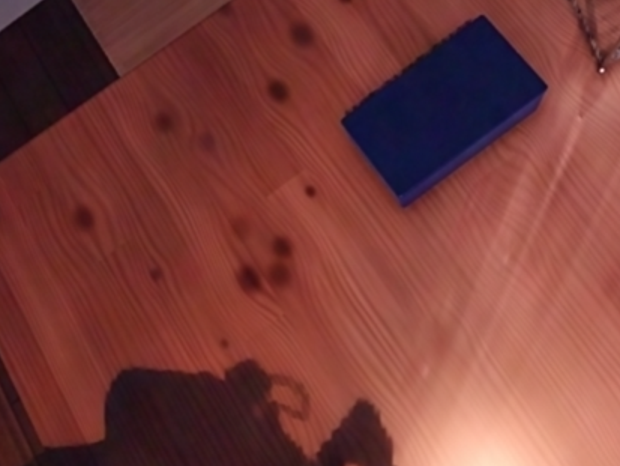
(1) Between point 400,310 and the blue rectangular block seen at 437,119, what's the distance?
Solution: Straight line: 16.6 centimetres.
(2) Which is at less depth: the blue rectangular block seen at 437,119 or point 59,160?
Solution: The blue rectangular block seen at 437,119 is closest.
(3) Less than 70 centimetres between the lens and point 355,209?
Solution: Yes
